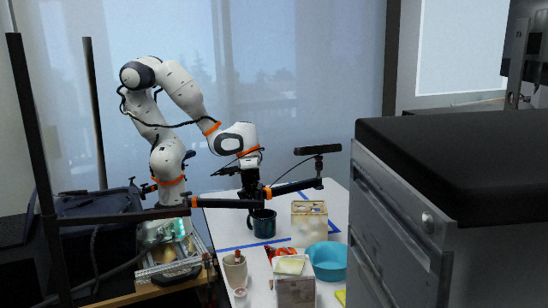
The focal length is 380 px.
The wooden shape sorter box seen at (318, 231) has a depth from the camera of 1.5 m.
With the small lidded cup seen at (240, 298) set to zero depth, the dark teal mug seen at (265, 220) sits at 0.4 m.
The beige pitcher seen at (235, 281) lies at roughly 1.2 m from the camera.
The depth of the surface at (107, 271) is 1.4 m.
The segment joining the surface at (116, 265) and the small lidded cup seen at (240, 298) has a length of 0.5 m.
